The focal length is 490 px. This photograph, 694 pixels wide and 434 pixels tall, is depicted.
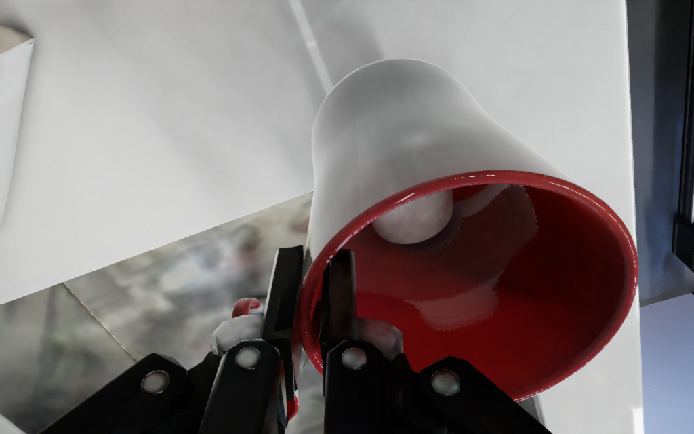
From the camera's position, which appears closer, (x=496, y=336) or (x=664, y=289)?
(x=496, y=336)

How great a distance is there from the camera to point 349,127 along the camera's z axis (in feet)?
0.525

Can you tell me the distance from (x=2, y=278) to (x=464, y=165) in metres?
0.308

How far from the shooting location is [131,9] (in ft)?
0.726

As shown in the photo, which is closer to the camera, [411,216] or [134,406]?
[134,406]

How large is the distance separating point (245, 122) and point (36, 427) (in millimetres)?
360

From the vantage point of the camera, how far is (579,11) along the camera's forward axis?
0.236 m

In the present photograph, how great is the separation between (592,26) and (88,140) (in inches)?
10.31

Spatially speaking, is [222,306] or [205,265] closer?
[205,265]

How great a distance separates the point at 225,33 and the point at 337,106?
0.083m

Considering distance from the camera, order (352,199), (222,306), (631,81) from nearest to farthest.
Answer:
1. (352,199)
2. (631,81)
3. (222,306)

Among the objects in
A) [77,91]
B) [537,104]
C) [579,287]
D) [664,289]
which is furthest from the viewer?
[664,289]

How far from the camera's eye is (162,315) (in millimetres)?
555

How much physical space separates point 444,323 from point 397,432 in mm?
81

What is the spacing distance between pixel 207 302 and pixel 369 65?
425mm

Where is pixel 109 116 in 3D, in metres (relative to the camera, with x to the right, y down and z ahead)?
(-0.121, -0.051, 0.248)

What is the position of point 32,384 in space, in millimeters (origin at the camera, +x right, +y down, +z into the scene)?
(-281, 150, 434)

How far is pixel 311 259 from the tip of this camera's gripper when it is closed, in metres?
0.028

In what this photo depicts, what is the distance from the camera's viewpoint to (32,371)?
0.439 meters

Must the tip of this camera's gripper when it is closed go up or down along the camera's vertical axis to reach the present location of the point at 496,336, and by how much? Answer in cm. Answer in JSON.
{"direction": "down", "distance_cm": 2.4}

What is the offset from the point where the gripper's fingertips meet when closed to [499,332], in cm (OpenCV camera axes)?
(6.2, 2.2, 1.9)

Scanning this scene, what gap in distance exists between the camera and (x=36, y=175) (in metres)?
0.262

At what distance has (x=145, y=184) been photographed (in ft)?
0.884

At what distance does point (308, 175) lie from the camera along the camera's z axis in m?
0.274

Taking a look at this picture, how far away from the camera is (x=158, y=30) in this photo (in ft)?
0.745

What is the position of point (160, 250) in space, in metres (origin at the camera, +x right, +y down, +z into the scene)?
(-0.193, 0.035, 0.504)

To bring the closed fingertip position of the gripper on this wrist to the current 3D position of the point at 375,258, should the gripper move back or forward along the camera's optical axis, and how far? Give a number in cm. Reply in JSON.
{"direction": "forward", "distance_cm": 5.3}
